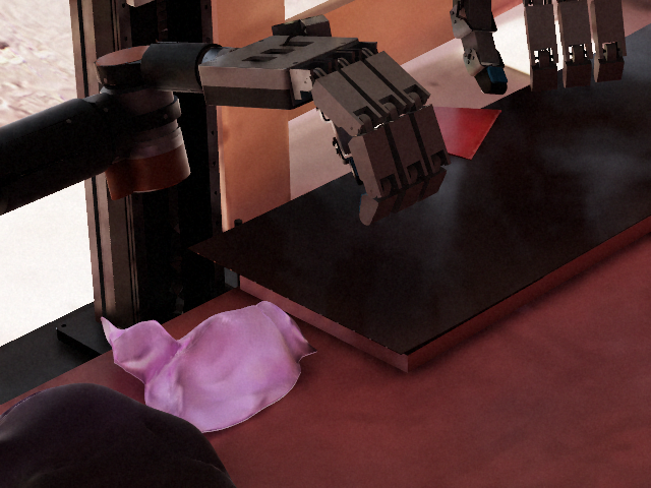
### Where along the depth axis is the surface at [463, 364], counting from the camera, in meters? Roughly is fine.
1.9

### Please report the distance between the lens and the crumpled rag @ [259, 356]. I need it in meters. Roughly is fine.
1.8

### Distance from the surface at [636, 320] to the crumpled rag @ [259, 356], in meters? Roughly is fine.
0.3

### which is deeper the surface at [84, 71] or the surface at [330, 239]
surface at [84, 71]

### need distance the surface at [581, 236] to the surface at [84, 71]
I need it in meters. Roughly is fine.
0.8

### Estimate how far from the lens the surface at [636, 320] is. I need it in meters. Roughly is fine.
1.9

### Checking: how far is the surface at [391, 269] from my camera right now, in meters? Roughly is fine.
2.0

